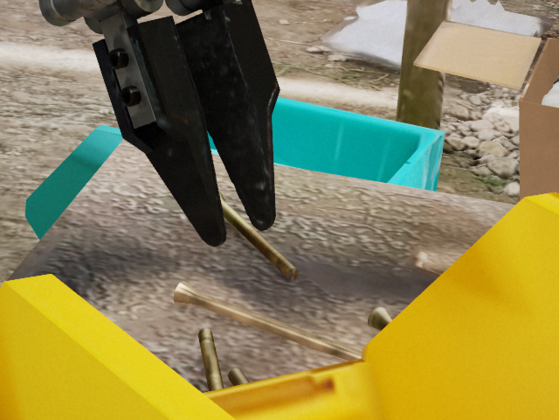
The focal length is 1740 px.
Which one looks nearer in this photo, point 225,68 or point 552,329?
point 552,329

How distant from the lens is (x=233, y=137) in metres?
0.46

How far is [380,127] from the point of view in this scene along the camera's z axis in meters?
1.18

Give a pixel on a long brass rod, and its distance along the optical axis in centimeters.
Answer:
(216,372), 53.9 centimeters

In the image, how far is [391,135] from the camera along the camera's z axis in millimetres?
1178

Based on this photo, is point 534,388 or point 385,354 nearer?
point 534,388

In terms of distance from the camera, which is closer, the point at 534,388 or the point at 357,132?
the point at 534,388

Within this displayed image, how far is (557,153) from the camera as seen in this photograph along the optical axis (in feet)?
1.98

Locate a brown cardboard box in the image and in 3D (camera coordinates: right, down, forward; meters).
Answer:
(479, 60), at (0.074, -0.055, 0.638)

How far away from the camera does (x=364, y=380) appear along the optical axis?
0.45m

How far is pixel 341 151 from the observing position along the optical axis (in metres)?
1.19

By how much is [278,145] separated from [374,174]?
0.232 ft

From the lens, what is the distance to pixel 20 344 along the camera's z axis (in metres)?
0.32

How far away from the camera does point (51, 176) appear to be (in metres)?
1.12

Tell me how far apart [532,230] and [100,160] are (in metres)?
0.73

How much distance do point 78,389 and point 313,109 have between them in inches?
35.21

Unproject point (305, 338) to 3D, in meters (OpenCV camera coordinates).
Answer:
(0.009, 0.042, 0.574)

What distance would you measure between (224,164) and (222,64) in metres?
0.03

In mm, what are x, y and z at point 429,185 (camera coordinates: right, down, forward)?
(101, -16, 1171)

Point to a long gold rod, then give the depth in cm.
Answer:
(183, 290), 59.3 cm
